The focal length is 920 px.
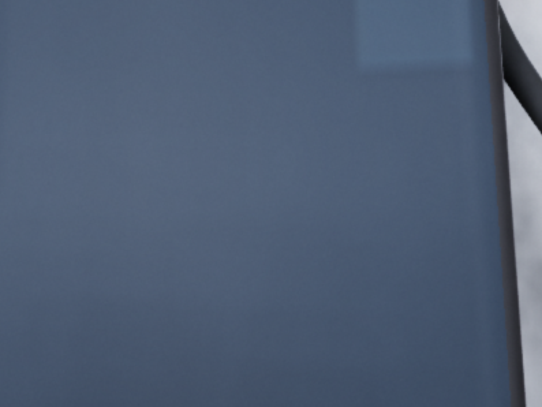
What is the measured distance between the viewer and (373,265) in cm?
10.4

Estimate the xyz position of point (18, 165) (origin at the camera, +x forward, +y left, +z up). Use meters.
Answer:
(0.110, 0.030, 0.004)

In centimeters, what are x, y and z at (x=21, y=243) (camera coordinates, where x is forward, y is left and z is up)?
(10.8, 2.9, -0.5)

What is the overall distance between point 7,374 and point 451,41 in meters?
0.065

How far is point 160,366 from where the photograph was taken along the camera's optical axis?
0.103 m

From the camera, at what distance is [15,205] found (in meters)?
0.109

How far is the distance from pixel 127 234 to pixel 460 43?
4.5 centimetres

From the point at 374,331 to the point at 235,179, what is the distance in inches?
0.94

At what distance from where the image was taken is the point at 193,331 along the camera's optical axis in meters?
0.104

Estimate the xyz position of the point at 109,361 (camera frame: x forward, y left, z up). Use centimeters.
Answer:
(10.4, 1.8, -1.8)

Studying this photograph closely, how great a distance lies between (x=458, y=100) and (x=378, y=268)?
0.073 feet

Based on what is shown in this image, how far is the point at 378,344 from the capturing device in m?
0.102

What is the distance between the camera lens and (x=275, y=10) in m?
0.112

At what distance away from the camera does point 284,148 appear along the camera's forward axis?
10.8 centimetres

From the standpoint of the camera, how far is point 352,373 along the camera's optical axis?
0.333 feet

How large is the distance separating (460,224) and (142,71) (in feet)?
0.138

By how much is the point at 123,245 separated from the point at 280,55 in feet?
0.096

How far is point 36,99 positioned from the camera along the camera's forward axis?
0.366ft
